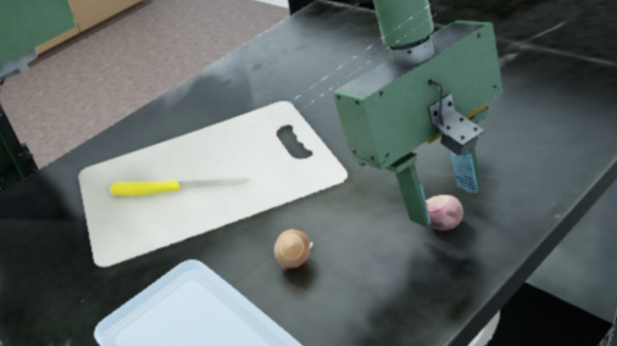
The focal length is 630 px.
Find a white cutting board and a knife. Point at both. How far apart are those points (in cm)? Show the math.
White cutting board: at (167, 212), depth ~ 75.6 cm
Knife: at (116, 188), depth ~ 79.8 cm
Gap in the image plane ~ 7.5 cm
Depth gap = 79.8 - 75.6 = 4.2 cm
Distance = sqrt(gap in the image plane**2 + depth gap**2) = sqrt(7.5**2 + 4.2**2) = 8.6 cm
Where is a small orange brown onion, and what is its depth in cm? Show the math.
Location: (292, 252)
Opposite edges: (292, 229), (292, 267)
Apparent span = 267 - 229 = 38 px
Actual span ~ 3.9 cm
Distance from the camera = focal length * actual span / apparent span = 630 * 3.9 / 38 = 64.7 cm
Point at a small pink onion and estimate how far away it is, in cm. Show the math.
Location: (451, 210)
Opposite edges: (442, 194), (449, 228)
Apparent span = sqrt((449 - 442)**2 + (228 - 194)**2) = 35 px
Actual span ~ 3.5 cm
Distance from the camera = focal length * actual span / apparent span = 630 * 3.5 / 35 = 63.0 cm
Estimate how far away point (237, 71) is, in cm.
99.9
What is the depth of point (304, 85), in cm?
92.3
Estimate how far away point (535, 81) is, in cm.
81.4
